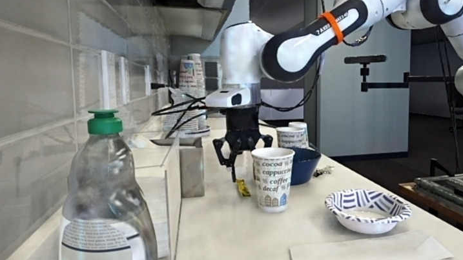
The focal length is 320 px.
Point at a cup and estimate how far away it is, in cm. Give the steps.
Pixel: (270, 168)
Edges: (272, 147), (272, 212)
Size in pixels = 212 − 147 = 65 px
True size ≈ 13.4 cm
Distance = focal length × true size ÷ size in pixels = 320 × 13.4 ÷ 65 = 66.0 cm
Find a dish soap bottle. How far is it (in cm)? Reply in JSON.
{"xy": [95, 218], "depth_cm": 29.8}
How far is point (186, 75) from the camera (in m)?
1.429
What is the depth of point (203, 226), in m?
0.566
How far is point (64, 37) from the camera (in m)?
0.414
